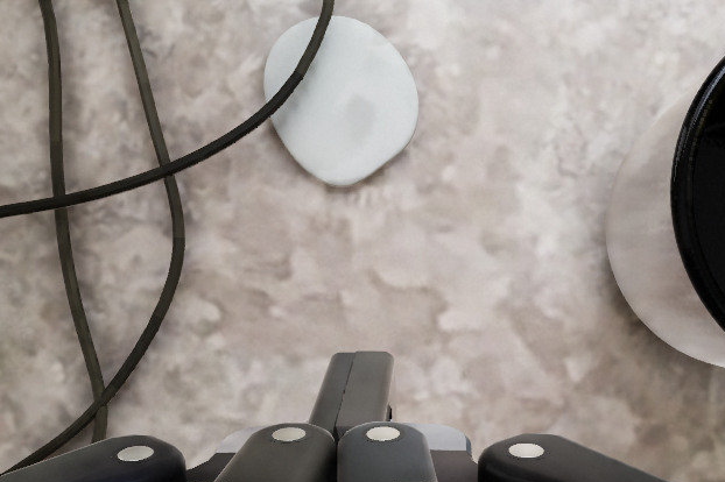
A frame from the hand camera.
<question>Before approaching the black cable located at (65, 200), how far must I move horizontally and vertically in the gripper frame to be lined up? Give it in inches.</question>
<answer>3.4 inches to the left and 0.8 inches up</answer>
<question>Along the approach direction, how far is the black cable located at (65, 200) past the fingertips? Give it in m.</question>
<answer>Approx. 0.096 metres</answer>
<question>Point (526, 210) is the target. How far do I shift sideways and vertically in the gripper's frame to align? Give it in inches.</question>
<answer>1.5 inches to the right and 0.5 inches up</answer>
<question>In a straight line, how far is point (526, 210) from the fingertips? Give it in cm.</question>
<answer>Approx. 12.8 centimetres</answer>
